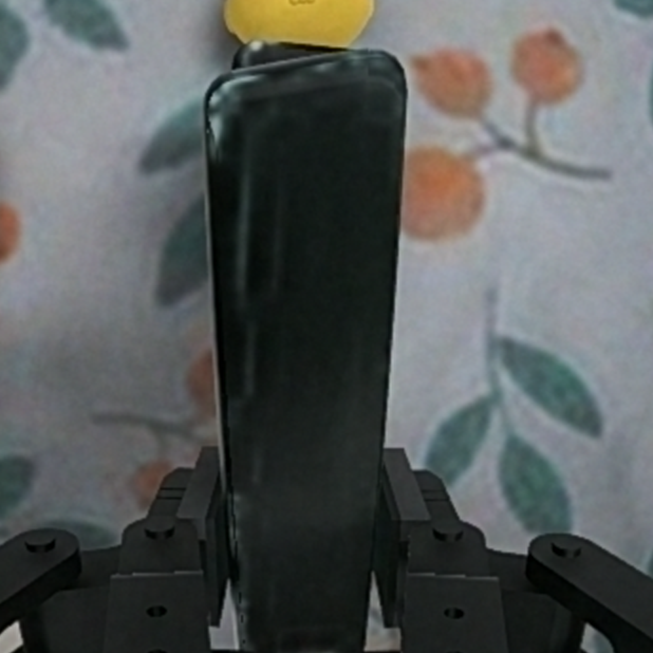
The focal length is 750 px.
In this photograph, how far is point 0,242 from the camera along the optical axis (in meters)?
0.20

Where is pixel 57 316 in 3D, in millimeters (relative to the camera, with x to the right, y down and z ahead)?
(-79, -4, 210)

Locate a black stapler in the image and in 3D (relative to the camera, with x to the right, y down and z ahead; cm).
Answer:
[319, 437], at (-0.1, 1.8, 12.0)

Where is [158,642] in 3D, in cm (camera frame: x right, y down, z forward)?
(-1.9, 3.5, 7.6)

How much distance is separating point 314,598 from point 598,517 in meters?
0.14

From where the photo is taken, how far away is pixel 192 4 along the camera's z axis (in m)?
0.19

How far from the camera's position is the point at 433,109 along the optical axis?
0.671ft

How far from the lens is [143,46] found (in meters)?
0.20

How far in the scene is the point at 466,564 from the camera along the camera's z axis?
0.10m

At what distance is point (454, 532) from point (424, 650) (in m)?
0.04

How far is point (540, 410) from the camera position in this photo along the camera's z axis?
0.23 meters

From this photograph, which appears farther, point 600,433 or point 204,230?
point 600,433

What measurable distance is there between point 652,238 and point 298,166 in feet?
0.49

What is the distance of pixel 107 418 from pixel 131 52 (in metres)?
0.11

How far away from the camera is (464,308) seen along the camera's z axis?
0.22 metres

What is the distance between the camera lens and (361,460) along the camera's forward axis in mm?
123

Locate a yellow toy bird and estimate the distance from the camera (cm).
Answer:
[321, 6], 16.5 cm
